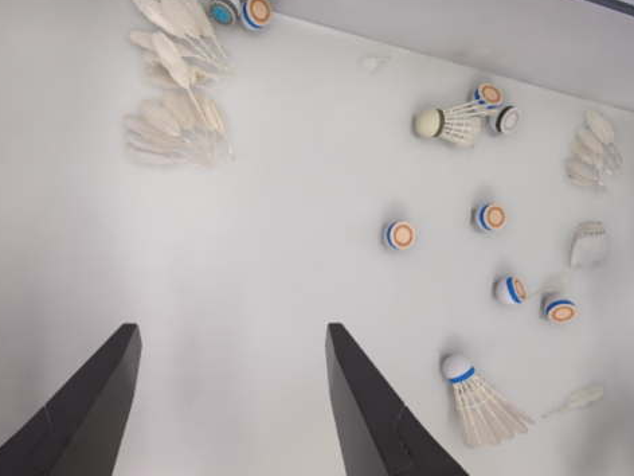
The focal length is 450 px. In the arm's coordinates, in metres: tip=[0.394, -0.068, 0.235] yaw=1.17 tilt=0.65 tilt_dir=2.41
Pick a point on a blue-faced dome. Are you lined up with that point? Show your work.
Blue-faced dome: at (223, 4)
Where the gripper would land, going straight down: (178, 271)
Error right in the picture: about 0.036 m
Error up in the picture: about 0.225 m
Picture right, in the arm's axes = (cos(yaw), sin(yaw)) = (cos(1.17), sin(1.17)) = (0.390, 0.921)
Picture up, in the arm's axes = (-sin(yaw), cos(yaw)) = (-0.921, 0.390)
Move = error right * picture right + error up * picture up = 0.036 * (0.390, 0.921) + 0.225 * (-0.921, 0.390) = (-0.193, 0.121) m
Goal = tip + move = (0.394, -0.068) + (-0.193, 0.121) = (0.201, 0.053) m
Distance to move = sqrt((-0.193)^2 + 0.121^2) = 0.228 m
Lined up (within 0.02 m)? 0.228 >= 0.02, so no
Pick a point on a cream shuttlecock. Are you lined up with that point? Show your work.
Cream shuttlecock: at (431, 127)
Where the gripper would land, going straight down: (178, 271)
Error right in the picture: about 0.235 m
Error up in the picture: about 0.134 m
Picture right, in the arm's axes = (cos(yaw), sin(yaw)) = (cos(1.17), sin(1.17)) = (0.390, 0.921)
Picture up, in the arm's axes = (-sin(yaw), cos(yaw)) = (-0.921, 0.390)
Move = error right * picture right + error up * picture up = 0.235 * (0.390, 0.921) + 0.134 * (-0.921, 0.390) = (-0.032, 0.269) m
Goal = tip + move = (0.394, -0.068) + (-0.032, 0.269) = (0.362, 0.201) m
Distance to move = sqrt((-0.032)^2 + 0.269^2) = 0.271 m
Lined up (within 0.02 m)? 0.271 >= 0.02, so no
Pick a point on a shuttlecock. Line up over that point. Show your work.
Shuttlecock: at (484, 424)
Where the gripper would land, going straight down: (178, 271)
Error right in the picture: about 0.275 m
Error up in the picture: about -0.141 m
Picture right, in the arm's axes = (cos(yaw), sin(yaw)) = (cos(1.17), sin(1.17)) = (0.390, 0.921)
Picture up, in the arm's axes = (-sin(yaw), cos(yaw)) = (-0.921, 0.390)
Move = error right * picture right + error up * picture up = 0.275 * (0.390, 0.921) + (-0.141) * (-0.921, 0.390) = (0.237, 0.198) m
Goal = tip + move = (0.394, -0.068) + (0.237, 0.198) = (0.631, 0.130) m
Distance to move = sqrt(0.237^2 + 0.198^2) = 0.309 m
Lined up before the move (within 0.02 m)? 0.309 >= 0.02, so no
